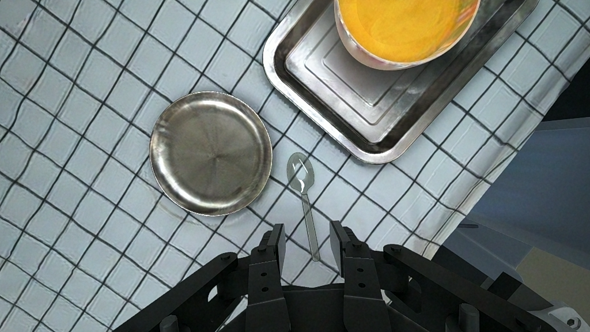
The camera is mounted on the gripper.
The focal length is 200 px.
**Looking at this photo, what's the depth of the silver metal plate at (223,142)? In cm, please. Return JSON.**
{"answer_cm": 23.4}

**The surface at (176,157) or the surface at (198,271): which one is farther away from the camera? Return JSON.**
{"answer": "surface at (176,157)"}

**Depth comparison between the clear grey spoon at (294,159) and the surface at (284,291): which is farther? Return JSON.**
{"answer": "clear grey spoon at (294,159)"}

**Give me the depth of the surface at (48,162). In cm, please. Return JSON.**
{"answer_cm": 24.3}

